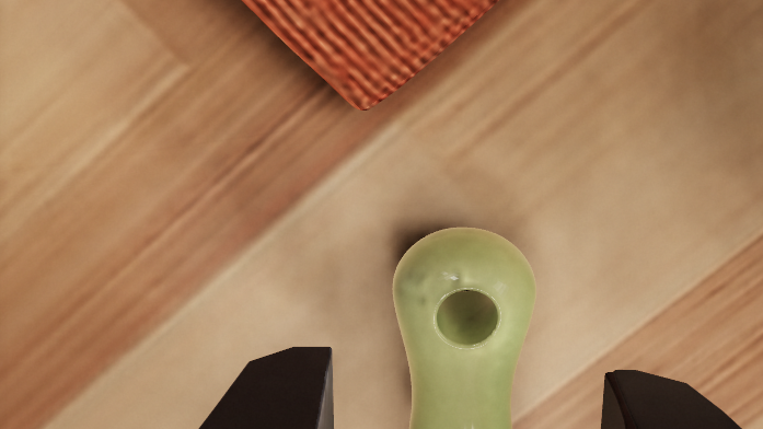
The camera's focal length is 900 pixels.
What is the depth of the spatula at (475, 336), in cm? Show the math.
True size ≈ 2.0 cm
Edges: (402, 338), (525, 336)
Apparent size = √((525 − 402)² + (338 − 336)²) = 123 px
Distance from the camera = focal length × true size / apparent size = 900 × 2.0 / 123 = 14.6 cm
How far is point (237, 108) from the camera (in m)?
0.154
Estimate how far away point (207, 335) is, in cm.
16.7
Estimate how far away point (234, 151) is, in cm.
15.7
